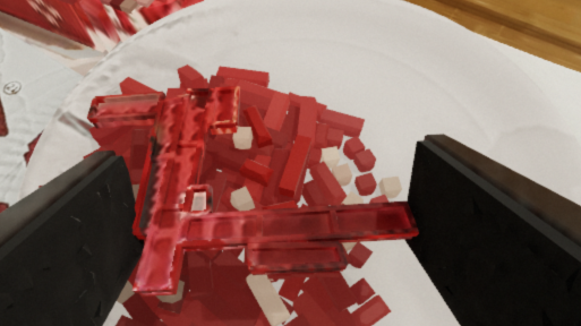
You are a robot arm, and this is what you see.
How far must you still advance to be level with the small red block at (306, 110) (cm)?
5.7
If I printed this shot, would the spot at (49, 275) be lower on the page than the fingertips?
yep
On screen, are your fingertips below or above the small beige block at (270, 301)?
above
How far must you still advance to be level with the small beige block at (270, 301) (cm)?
0.5
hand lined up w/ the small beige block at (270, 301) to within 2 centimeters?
nope
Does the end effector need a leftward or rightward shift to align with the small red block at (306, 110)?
right
